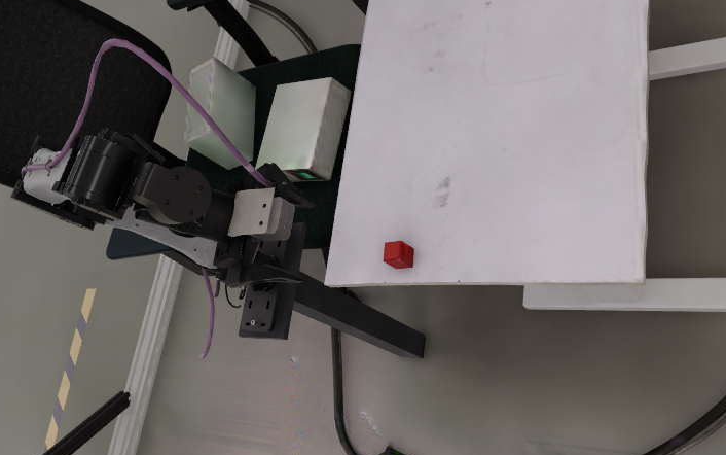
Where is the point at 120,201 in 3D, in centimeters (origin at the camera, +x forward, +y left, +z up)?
(75.3, 26.3, 2.9)

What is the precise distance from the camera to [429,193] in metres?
1.16

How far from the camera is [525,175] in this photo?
3.555 ft

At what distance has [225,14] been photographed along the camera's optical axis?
5.093ft

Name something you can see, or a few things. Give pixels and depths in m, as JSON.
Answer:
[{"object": "white box", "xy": [306, 138], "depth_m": 1.415}]

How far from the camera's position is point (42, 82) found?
1490mm

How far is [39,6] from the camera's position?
1.48 meters

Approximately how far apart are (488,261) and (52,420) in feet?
6.01

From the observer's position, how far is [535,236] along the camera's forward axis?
104.3cm

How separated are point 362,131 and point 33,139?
71.4 cm

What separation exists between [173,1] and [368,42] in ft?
1.56

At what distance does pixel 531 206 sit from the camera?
3.485 feet

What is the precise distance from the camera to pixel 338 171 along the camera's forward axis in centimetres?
144.1

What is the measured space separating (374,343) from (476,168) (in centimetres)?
58.2

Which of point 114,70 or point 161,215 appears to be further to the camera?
point 114,70

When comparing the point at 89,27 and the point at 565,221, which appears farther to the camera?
the point at 89,27

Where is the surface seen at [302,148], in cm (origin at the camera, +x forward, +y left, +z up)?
(141.1, 12.0, 15.7)

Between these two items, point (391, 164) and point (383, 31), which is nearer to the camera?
point (391, 164)
